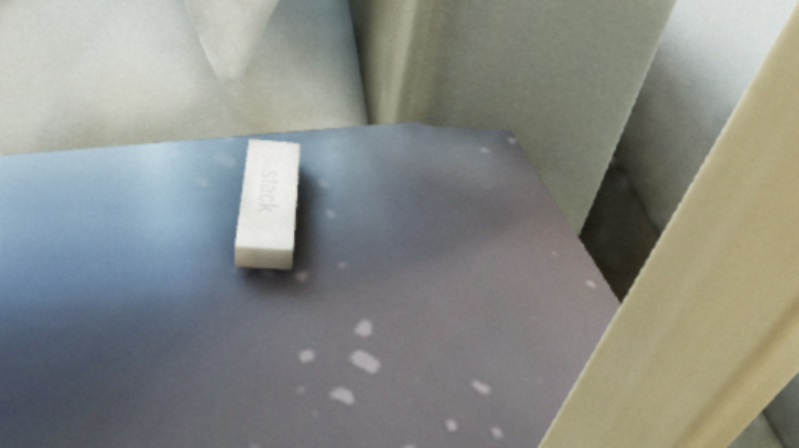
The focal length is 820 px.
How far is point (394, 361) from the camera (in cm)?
36.2
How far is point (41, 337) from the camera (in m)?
0.333
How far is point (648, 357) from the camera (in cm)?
23.8
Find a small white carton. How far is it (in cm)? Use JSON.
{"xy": [264, 177], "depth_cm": 40.4}
